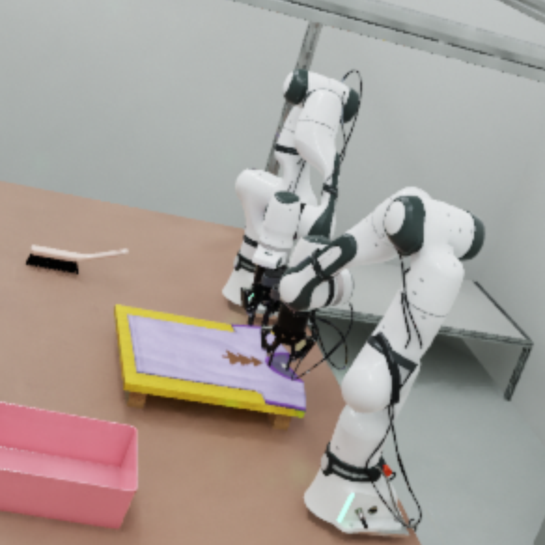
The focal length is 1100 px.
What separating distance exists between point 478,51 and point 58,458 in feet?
4.495

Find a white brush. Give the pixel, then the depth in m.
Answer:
(36, 256), 3.168 m

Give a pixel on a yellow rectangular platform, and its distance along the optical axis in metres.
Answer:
[135,394], 2.591 metres

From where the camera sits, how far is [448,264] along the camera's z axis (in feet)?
7.030

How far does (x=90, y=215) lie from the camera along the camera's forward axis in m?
3.683

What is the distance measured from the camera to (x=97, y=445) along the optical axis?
232.7 centimetres

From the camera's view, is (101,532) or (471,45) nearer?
(471,45)

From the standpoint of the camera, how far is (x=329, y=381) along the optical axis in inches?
119.44

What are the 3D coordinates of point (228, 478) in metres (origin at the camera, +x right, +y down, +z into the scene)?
(-0.097, 0.457, 2.436)

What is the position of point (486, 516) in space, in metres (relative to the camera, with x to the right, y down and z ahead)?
(0.798, 0.910, 4.082)

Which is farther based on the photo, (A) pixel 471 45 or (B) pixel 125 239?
(B) pixel 125 239

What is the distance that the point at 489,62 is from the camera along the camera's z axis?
1342 millimetres

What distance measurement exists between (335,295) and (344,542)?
0.548 metres

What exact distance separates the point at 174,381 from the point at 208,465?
0.825 feet

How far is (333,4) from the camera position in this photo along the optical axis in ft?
4.198

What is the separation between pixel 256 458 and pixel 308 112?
0.956 m

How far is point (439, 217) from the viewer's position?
85.33 inches

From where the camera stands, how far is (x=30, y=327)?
283.0cm

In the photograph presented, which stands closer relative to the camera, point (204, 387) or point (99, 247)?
point (204, 387)

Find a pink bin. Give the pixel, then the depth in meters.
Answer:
[45, 460], 2.298 meters
